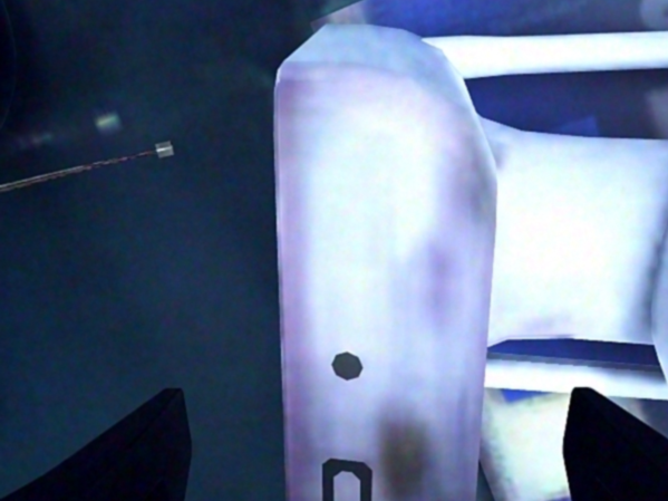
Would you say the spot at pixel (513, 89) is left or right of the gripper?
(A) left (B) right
B

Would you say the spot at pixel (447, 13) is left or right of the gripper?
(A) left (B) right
B

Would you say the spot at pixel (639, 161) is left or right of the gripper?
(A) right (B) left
A

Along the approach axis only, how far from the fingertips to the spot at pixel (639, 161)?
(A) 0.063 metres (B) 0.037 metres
A

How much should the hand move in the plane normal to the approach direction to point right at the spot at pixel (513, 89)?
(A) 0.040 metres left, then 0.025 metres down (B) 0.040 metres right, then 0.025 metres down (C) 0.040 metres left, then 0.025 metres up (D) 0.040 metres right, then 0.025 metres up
D

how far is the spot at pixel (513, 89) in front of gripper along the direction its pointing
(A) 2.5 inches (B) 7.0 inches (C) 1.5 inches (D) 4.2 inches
D

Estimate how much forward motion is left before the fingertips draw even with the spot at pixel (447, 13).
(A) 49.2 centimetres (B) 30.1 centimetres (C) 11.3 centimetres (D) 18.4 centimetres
C

